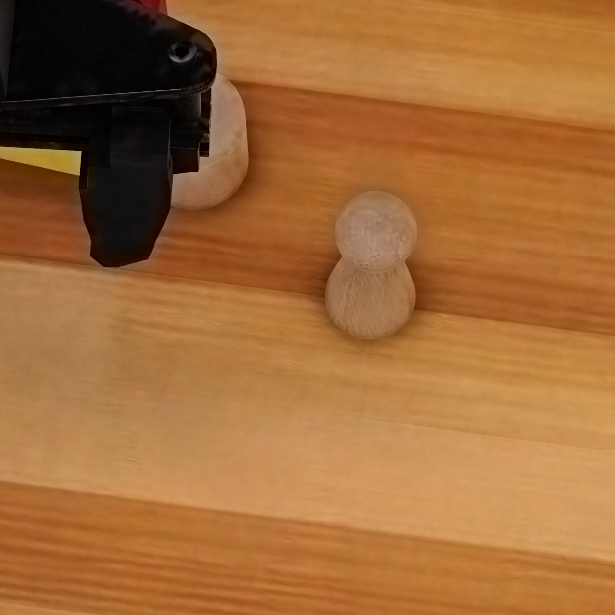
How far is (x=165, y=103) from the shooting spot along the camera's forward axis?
0.397 metres

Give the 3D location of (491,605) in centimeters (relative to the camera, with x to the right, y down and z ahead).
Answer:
(4.7, 7.7, 55.4)

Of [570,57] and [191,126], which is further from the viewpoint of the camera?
[570,57]

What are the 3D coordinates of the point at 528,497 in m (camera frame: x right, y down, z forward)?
(0.058, 0.050, 0.563)

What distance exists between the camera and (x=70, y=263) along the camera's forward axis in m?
0.582

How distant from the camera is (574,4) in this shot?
605 mm

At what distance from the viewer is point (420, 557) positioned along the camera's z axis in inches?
21.96

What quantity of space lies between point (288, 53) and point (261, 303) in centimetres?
7.2

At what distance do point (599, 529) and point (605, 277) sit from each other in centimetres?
6.9

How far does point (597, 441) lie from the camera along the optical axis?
56.7 centimetres

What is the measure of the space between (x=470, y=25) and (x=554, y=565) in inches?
6.04

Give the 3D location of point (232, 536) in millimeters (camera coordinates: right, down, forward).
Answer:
(-20, 59, 560)

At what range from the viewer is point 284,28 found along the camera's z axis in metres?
0.603

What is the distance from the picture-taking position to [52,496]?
0.563m

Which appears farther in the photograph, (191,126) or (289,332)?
(289,332)

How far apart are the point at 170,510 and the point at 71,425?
3.5 cm

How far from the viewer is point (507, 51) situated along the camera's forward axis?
601 mm

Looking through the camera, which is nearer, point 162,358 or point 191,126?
point 191,126

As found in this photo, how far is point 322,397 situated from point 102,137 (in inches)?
7.14

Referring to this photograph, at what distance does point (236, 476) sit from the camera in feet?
1.852

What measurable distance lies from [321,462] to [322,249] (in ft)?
0.194
